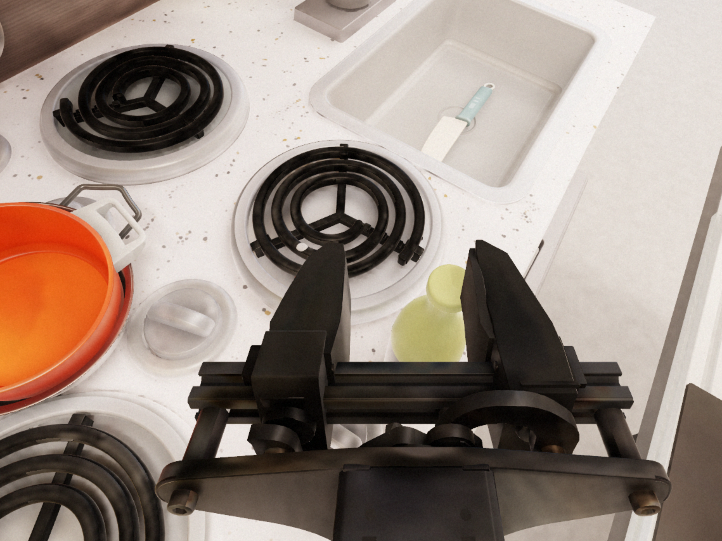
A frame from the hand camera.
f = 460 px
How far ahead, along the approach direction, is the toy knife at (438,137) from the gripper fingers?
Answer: Approximately 0.289 m
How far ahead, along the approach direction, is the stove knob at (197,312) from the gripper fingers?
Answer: Approximately 0.053 m
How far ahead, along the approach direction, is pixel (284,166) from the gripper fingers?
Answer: Approximately 0.147 m
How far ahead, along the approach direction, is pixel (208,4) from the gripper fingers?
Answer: Approximately 0.337 m
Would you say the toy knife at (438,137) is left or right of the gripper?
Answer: Right
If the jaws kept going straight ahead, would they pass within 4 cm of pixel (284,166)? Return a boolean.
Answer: False
